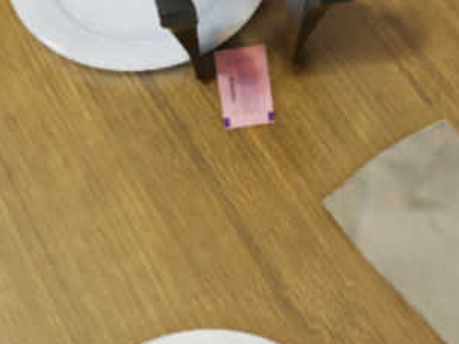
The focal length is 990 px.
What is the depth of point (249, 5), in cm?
68.5
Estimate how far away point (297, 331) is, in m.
0.58
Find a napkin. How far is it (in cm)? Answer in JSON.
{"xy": [402, 217], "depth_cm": 61.2}
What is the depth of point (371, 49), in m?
0.68
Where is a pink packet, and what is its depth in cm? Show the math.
Pixel: (238, 64)
Endpoints: (219, 90), (269, 82)
Size in the image = sqrt((269 - 219)**2 + (90 - 82)**2) = 51 px
Real size ~ 3.4 cm
Distance from the camera = focal length * real size / size in the image = 990 * 3.4 / 51 = 66.0 cm
